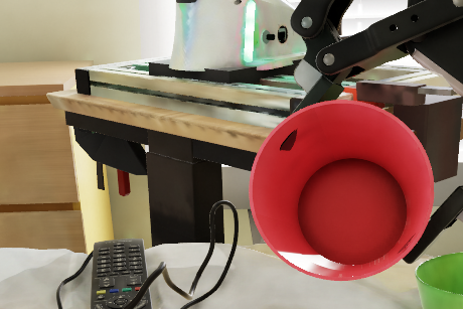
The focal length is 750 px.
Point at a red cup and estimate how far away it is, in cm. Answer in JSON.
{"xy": [358, 211], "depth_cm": 38.1}
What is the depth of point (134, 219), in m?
2.095
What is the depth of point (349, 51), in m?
0.314
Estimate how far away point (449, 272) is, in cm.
58.8
